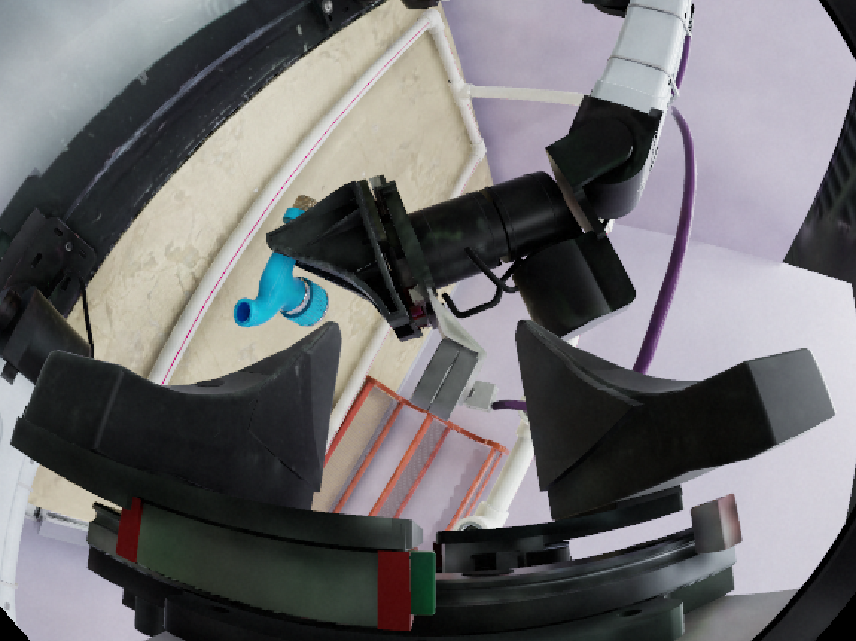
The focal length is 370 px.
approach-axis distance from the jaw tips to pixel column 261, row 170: 12 in
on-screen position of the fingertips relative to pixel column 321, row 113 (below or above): Below
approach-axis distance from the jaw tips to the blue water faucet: 3 in
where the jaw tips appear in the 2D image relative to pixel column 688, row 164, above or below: Below
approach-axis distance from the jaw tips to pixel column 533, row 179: 5 in
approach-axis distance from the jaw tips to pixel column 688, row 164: 2 in
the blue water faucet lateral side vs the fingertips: Left
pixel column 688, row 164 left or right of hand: Right
